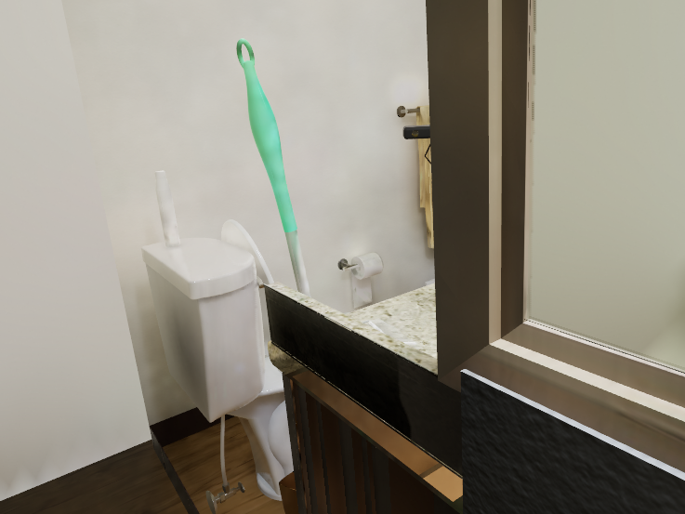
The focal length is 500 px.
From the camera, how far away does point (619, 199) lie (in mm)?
260

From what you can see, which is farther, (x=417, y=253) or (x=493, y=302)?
(x=417, y=253)

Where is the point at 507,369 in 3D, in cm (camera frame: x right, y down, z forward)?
(10.7, 7.3, 32.8)

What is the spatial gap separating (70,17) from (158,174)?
0.547 metres

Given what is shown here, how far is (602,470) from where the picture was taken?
282 millimetres

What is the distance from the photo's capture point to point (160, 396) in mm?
1770

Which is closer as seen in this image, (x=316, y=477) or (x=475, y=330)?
(x=475, y=330)

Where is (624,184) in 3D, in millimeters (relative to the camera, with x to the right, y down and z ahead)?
(144, -37, 256)

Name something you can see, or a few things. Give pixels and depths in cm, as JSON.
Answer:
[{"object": "toilet paper", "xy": [376, 266], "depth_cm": 209.1}, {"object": "white upright bar", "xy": [164, 184], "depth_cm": 133.5}, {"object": "toilet tank lid", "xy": [237, 267], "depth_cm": 114.0}]

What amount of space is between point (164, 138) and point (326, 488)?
4.344 ft

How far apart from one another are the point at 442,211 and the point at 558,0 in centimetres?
13.9

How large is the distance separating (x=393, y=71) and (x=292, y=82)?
49.8cm

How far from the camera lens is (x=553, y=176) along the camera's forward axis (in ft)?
0.942

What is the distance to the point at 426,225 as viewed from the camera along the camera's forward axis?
2.372 metres

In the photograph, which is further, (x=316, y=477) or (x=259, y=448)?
(x=259, y=448)

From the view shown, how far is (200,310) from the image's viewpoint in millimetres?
1104

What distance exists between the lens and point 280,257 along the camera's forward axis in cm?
194.4

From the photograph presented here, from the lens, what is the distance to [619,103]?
0.248 m
